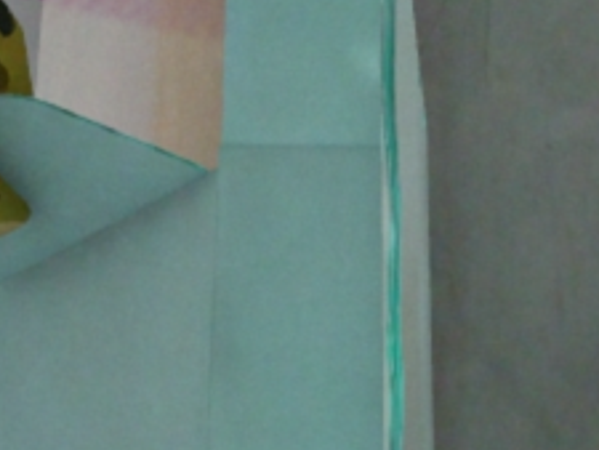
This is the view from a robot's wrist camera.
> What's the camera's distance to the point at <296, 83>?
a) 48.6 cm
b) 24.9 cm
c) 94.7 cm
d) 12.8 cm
b
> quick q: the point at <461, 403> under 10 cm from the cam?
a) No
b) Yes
a
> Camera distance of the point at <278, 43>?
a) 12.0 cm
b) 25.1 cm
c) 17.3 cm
b
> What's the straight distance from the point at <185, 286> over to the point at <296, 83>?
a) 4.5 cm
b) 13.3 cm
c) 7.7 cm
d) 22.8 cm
a
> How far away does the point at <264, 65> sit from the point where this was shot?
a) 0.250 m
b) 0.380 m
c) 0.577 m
a
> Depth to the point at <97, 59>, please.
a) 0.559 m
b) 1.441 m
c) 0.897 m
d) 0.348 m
a
